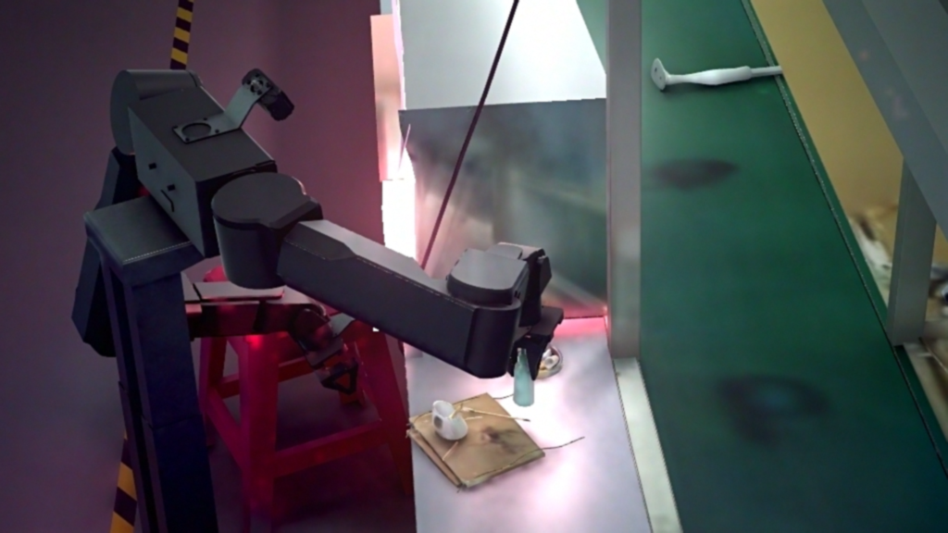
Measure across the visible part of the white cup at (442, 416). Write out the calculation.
True span ≈ 5.9 cm
Edges: (432, 406), (462, 437)
Span in pixels = √((462 − 432)² + (437 − 406)²) = 43 px
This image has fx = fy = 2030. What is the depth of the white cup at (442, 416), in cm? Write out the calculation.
Distance = focal length × true span / span in pixels = 2030 × 5.9 / 43 = 278.5 cm
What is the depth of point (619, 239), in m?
2.862
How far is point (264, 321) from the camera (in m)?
3.220
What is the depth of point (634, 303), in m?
2.924
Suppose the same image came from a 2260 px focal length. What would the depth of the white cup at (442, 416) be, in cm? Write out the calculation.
Distance = focal length × true span / span in pixels = 2260 × 5.9 / 43 = 310.1 cm
